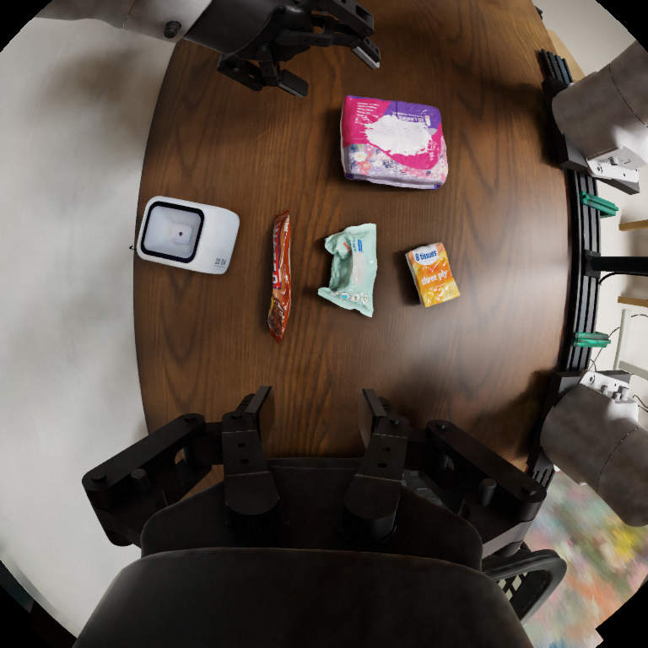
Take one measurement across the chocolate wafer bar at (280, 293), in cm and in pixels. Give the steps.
True span: about 17.3 cm
Endpoints: (277, 343), (285, 211)
Span in pixels = sqrt((285 - 277)^2 + (343 - 211)^2) = 132 px
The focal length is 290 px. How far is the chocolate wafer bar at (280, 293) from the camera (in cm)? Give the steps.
Distance = focal length * true span / span in pixels = 290 * 17.3 / 132 = 38.0 cm
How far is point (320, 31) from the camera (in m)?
0.33
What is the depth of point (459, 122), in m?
0.34
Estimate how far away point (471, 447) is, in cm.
8.7
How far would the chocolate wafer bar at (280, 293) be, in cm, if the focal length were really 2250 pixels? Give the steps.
Distance = focal length * true span / span in pixels = 2250 * 17.3 / 132 = 294.9 cm
